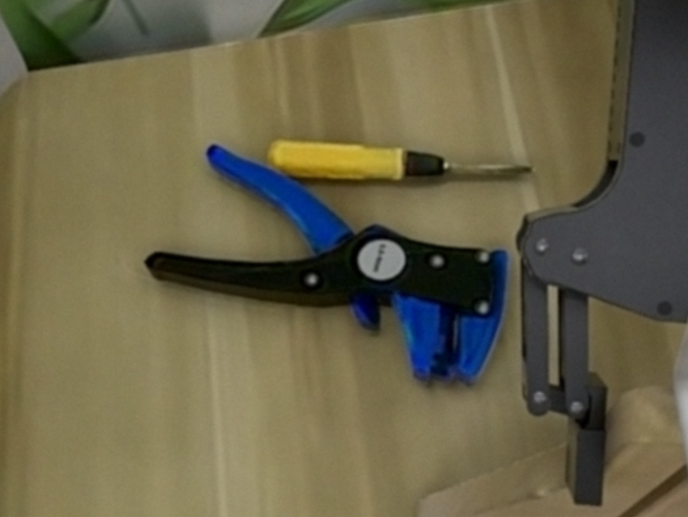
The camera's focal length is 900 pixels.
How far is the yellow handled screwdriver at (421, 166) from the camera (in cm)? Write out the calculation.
Physical size ≈ 12.8 cm
Endpoints: (268, 157), (520, 172)
Size in the image = √((520 - 268)² + (172 - 157)²) = 252 px
Depth = focal length × physical size / size in the image = 900 × 12.8 / 252 = 45.7 cm
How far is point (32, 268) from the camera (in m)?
0.47
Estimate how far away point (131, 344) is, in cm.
44.3
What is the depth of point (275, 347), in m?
0.43
